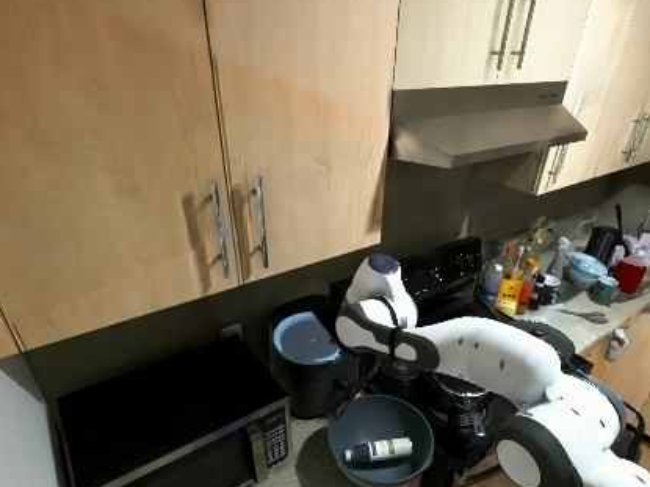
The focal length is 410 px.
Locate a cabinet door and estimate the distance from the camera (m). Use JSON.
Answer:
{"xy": [270, 2], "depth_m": 0.774}

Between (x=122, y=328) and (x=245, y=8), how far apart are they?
33.09 inches

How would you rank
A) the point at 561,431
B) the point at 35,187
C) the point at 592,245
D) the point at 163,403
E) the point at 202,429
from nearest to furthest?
the point at 561,431, the point at 35,187, the point at 202,429, the point at 163,403, the point at 592,245

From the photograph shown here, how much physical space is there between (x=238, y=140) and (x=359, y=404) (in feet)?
2.752

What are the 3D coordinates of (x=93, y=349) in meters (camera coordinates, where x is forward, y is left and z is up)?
(1.112, 0.613, -0.293)

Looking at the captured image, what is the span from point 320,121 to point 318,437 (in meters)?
0.921

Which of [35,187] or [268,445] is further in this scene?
[268,445]

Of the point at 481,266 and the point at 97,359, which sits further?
the point at 481,266

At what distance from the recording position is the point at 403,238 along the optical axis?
5.410ft

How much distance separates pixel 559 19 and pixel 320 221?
0.926 m

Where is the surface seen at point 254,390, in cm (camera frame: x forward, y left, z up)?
(105.1, 18.1, -39.1)

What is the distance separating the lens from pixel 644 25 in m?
1.506

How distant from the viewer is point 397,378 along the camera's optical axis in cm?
138.1

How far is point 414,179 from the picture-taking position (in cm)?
156.1

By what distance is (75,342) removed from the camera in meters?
1.080

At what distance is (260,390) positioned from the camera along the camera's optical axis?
1051mm

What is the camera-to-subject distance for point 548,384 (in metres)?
0.550

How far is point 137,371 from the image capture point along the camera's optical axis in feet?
3.680
